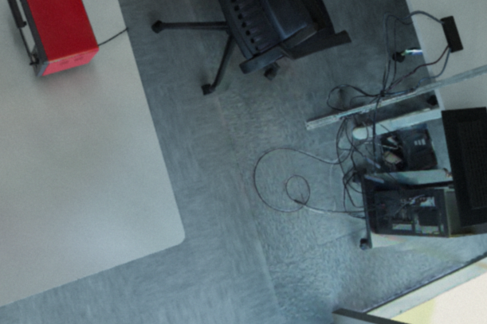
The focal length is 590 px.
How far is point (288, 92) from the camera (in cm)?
312.5
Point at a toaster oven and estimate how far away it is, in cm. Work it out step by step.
Position in the image: (56, 38)
Edges: (15, 23), (82, 0)
Apparent span = √((82 - 15)² + (23 - 0)²) = 71 px
True span ≈ 21.4 cm
Distance from the camera = focal length · true span / apparent span = 590 · 21.4 / 71 = 177.8 cm
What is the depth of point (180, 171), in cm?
283.8
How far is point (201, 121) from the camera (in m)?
2.918
